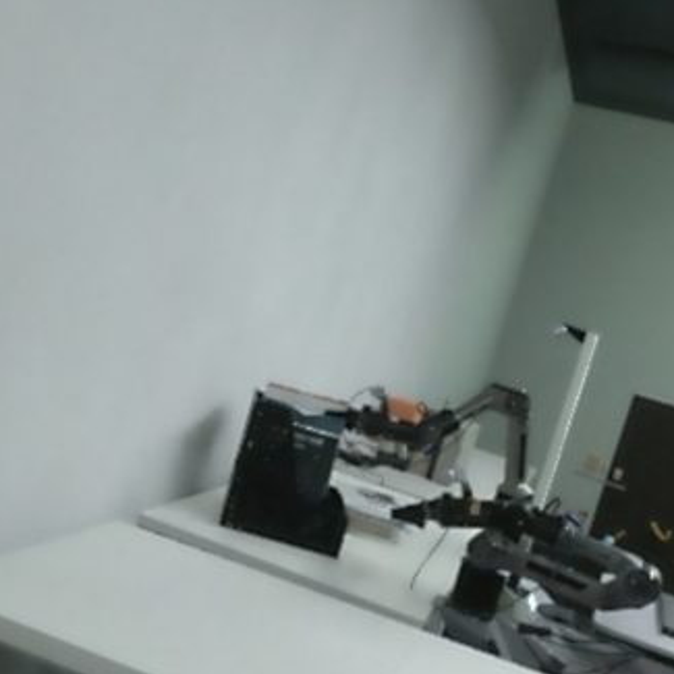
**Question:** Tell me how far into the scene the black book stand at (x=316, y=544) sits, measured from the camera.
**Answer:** 2.14 m

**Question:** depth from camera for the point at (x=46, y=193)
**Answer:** 1.41 m

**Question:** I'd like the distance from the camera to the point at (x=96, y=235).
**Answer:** 1.57 m

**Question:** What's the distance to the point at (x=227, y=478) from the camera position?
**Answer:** 2.51 m

